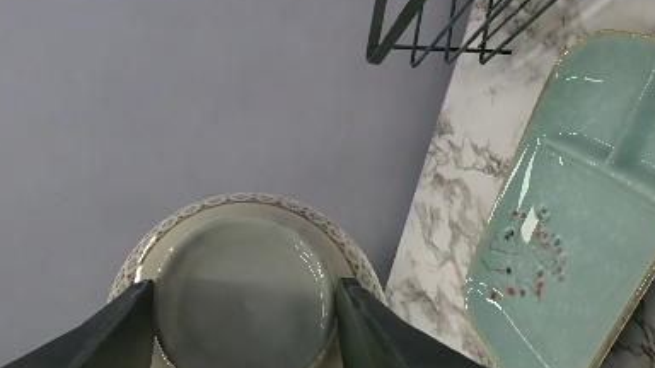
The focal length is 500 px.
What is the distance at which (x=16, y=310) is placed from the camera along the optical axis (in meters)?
0.606

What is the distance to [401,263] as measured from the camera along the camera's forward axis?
1.971 feet

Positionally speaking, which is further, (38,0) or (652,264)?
(38,0)

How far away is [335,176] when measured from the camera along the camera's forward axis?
2.015 ft

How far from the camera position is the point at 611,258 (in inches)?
12.05

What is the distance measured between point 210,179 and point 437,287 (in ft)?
0.927

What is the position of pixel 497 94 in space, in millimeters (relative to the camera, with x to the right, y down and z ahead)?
(143, -76, 465)

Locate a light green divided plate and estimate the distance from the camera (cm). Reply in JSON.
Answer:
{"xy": [626, 113], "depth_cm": 31.5}

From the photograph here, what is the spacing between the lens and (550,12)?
415mm

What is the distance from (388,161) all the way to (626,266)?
1.131ft

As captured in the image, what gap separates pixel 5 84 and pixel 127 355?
0.526 m

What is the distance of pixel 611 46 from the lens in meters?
0.319

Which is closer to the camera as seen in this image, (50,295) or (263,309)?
(263,309)

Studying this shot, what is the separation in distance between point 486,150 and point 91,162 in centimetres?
42.4

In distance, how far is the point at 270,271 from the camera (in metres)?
0.153

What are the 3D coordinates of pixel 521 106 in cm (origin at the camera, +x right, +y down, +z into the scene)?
(15.0, -6.0, 42.9)

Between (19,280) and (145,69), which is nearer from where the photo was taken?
(145,69)

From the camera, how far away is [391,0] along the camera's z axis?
21.93 inches
